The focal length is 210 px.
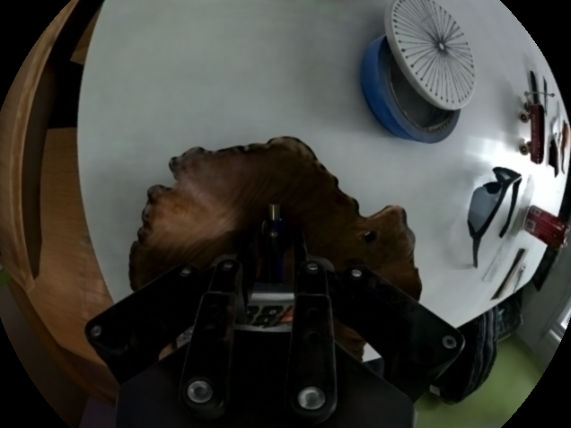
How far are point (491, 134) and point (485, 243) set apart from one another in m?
0.178

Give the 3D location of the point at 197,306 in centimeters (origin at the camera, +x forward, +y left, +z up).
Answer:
(8.3, 4.0, -4.2)

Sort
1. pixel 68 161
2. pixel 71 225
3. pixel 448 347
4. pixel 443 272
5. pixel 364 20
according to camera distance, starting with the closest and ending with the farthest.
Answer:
1. pixel 448 347
2. pixel 364 20
3. pixel 443 272
4. pixel 68 161
5. pixel 71 225

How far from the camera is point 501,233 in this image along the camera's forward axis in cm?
22.7

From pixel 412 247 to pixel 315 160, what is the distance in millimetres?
92

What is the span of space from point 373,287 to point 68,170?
1.356 metres

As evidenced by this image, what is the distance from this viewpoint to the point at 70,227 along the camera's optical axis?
76.4 cm

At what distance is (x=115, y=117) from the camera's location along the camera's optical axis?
0.112 m

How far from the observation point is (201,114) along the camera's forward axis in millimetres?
125

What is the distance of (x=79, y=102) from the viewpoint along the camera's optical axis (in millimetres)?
97

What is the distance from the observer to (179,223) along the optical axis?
107 millimetres

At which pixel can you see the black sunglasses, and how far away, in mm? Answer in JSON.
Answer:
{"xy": [482, 203], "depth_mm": 167}

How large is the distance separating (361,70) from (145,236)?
183 mm

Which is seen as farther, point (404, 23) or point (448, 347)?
point (404, 23)

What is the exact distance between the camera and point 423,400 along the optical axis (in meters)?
0.528

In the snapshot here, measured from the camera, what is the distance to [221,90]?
121 mm

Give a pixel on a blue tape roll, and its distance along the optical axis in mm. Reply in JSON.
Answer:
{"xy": [372, 91], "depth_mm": 121}

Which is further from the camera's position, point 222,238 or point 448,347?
point 222,238

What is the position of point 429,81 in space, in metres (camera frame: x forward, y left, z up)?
(0.102, -0.102, 0.094)

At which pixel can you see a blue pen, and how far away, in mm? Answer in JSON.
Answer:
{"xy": [274, 223], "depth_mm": 121}
